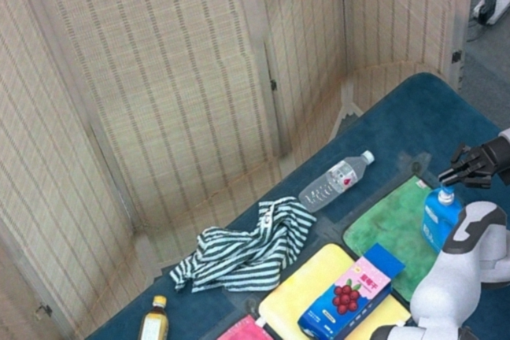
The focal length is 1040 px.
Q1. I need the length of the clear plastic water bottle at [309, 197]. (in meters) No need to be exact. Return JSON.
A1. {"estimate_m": 0.2}

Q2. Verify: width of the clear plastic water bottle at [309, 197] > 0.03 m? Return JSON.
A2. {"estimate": true}

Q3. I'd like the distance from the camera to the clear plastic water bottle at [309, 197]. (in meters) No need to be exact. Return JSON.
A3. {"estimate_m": 2.7}

